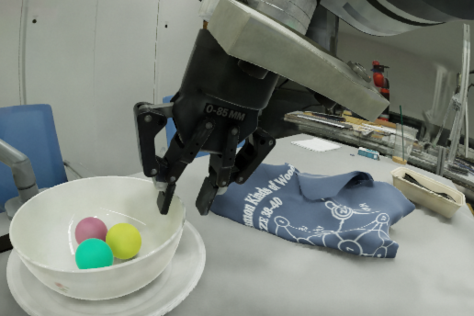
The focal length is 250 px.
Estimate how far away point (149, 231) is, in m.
0.292
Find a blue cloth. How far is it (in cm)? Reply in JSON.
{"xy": [344, 210], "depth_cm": 34.7}
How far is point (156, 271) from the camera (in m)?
0.196
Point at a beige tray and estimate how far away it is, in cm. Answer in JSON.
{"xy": [448, 211], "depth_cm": 39.6}
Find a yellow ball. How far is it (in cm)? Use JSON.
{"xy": [129, 244], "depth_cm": 24.0}
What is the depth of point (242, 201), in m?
0.388
